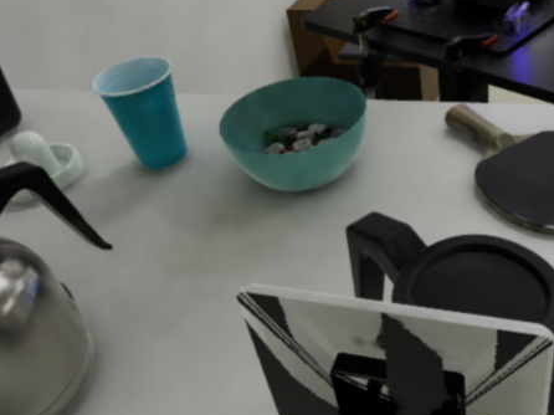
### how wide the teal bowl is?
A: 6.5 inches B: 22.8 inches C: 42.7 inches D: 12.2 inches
A

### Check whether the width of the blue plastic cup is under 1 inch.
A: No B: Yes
A

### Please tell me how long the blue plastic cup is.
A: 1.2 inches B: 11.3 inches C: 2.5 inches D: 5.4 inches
D

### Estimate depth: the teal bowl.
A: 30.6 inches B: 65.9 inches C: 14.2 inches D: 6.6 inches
A

